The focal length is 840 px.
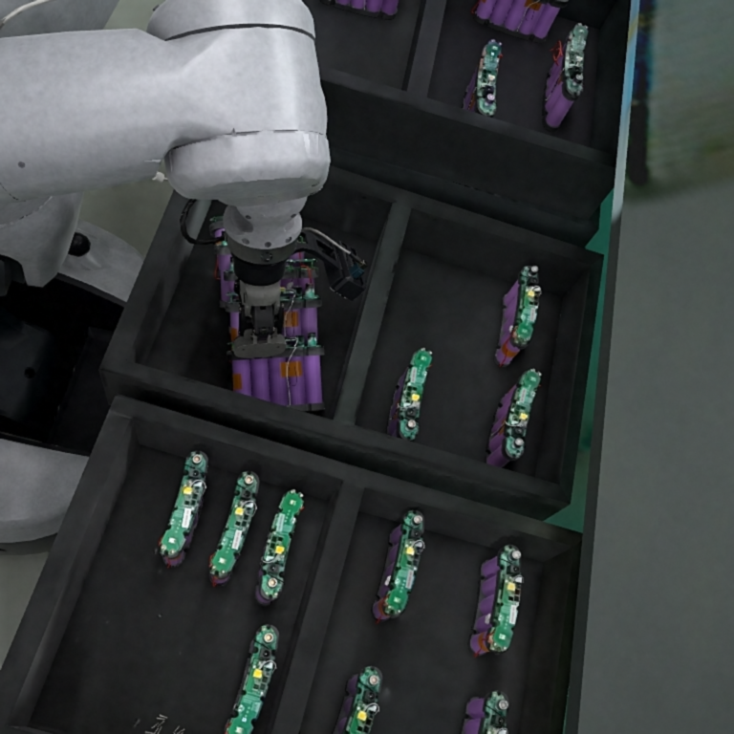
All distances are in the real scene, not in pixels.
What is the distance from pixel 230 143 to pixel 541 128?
0.80m

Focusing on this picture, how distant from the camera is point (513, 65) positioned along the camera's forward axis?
121.2cm

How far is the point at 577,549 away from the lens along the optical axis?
3.159ft

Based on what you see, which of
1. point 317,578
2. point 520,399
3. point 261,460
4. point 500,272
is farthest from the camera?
point 500,272

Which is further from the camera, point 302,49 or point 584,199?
point 584,199

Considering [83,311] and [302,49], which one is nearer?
[302,49]

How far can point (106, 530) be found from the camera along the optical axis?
0.96m

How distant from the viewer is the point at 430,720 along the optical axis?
950 mm

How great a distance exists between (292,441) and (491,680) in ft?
1.19

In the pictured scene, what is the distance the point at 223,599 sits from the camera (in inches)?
37.70

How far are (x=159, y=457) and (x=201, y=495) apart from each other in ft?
0.38

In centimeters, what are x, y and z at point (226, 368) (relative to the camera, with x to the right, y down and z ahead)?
(-17.8, 0.2, 106.8)

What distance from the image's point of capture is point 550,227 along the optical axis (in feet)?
3.84

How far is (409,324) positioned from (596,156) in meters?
0.32

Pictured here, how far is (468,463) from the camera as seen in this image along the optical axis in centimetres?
97.7

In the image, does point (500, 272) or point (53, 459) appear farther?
point (53, 459)

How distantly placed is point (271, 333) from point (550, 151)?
418 mm

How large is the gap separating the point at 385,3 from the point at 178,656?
2.930 ft

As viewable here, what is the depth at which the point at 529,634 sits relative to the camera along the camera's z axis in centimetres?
101.0

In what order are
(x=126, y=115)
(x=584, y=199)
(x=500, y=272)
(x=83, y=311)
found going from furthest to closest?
(x=83, y=311) > (x=500, y=272) > (x=584, y=199) > (x=126, y=115)

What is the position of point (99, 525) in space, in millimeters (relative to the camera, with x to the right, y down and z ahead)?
(-293, 173, 925)

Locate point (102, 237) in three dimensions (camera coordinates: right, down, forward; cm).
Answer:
(-47.9, -23.5, 153.1)

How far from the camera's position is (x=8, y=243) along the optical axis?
2.945 feet
